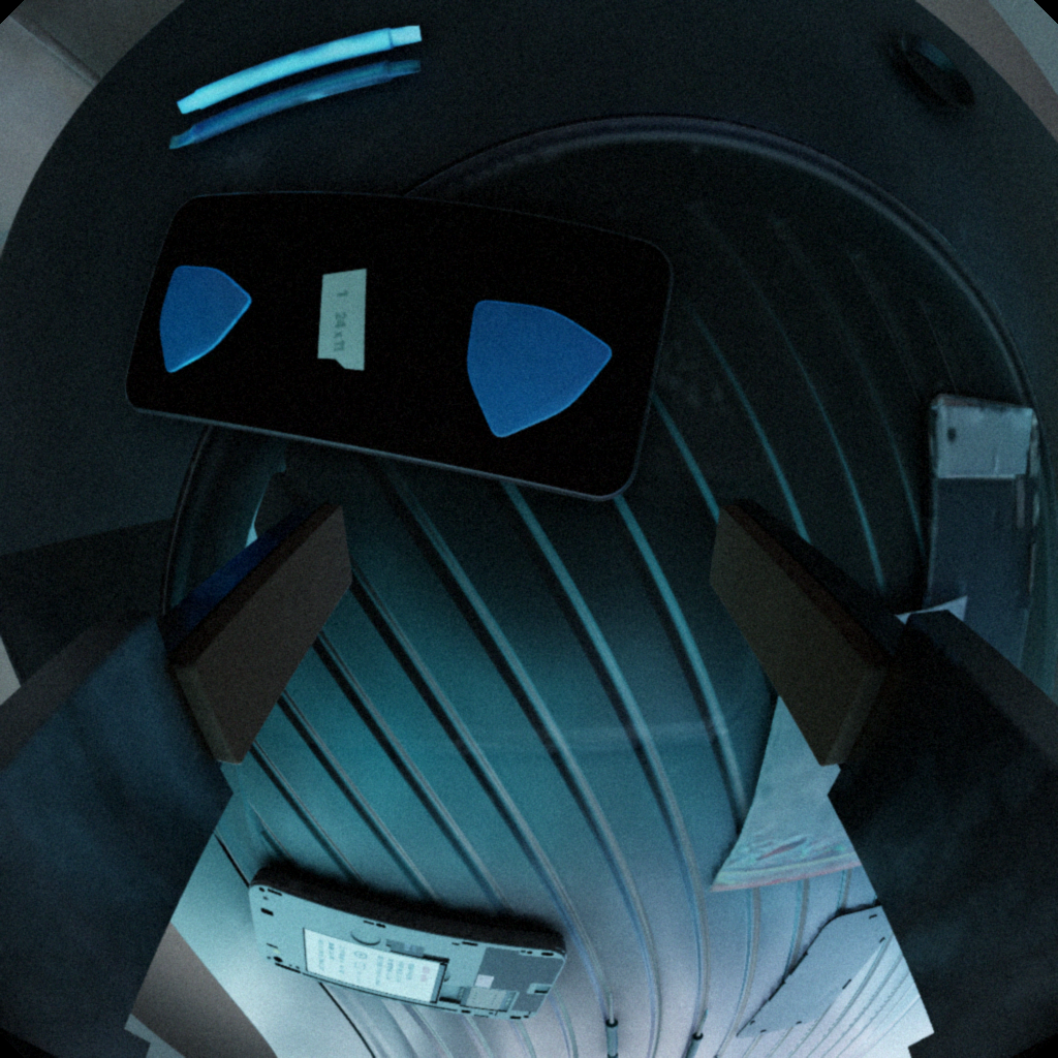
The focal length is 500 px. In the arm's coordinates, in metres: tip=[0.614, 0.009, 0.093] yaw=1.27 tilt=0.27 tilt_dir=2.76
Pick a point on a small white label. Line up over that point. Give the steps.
Small white label: at (338, 311)
Where the gripper would land: (527, 521)
Gap right in the picture ≈ -0.044 m
Gap up in the picture ≈ 0.050 m
Picture right, in the arm's axes = (cos(yaw), sin(yaw)) = (cos(1.27), sin(1.27)) = (0.296, 0.955)
Picture up, in the arm's axes = (-sin(yaw), cos(yaw)) = (-0.955, 0.296)
Move = gap right · picture right + gap up · picture up = -0.044 · (0.296, 0.955) + 0.050 · (-0.955, 0.296) = (-0.061, -0.027) m
Target = tip + move = (0.614, 0.009) + (-0.061, -0.027) = (0.553, -0.018) m
Distance to move = √((-0.061)² + (-0.027)²) = 0.067 m
Lined up before moving (within 0.02 m)? 0.067 ≥ 0.02, so no
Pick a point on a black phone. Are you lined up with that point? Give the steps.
Black phone: at (515, 256)
Where the gripper would land: (527, 521)
Gap right in the picture ≈ -0.003 m
Gap up in the picture ≈ 0.062 m
Picture right, in the arm's axes = (cos(yaw), sin(yaw)) = (cos(1.27), sin(1.27)) = (0.296, 0.955)
Picture up, in the arm's axes = (-sin(yaw), cos(yaw)) = (-0.955, 0.296)
Move = gap right · picture right + gap up · picture up = -0.003 · (0.296, 0.955) + 0.062 · (-0.955, 0.296) = (-0.060, 0.015) m
Target = tip + move = (0.614, 0.009) + (-0.060, 0.015) = (0.554, 0.024) m
Distance to move = √((-0.060)² + 0.015²) = 0.062 m
Lined up (within 0.02 m)? 0.062 ≥ 0.02, so no
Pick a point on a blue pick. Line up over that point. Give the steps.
Blue pick: at (514, 379)
Where the gripper would land: (527, 521)
Gap right in the picture ≈ -0.003 m
Gap up in the picture ≈ 0.033 m
Picture right, in the arm's axes = (cos(yaw), sin(yaw)) = (cos(1.27), sin(1.27)) = (0.296, 0.955)
Picture up, in the arm's axes = (-sin(yaw), cos(yaw)) = (-0.955, 0.296)
Move = gap right · picture right + gap up · picture up = -0.003 · (0.296, 0.955) + 0.033 · (-0.955, 0.296) = (-0.032, 0.007) m
Target = tip + move = (0.614, 0.009) + (-0.032, 0.007) = (0.582, 0.016) m
Distance to move = √((-0.032)² + 0.007²) = 0.033 m
Lined up before moving (within 0.02 m)? 0.033 ≥ 0.02, so no
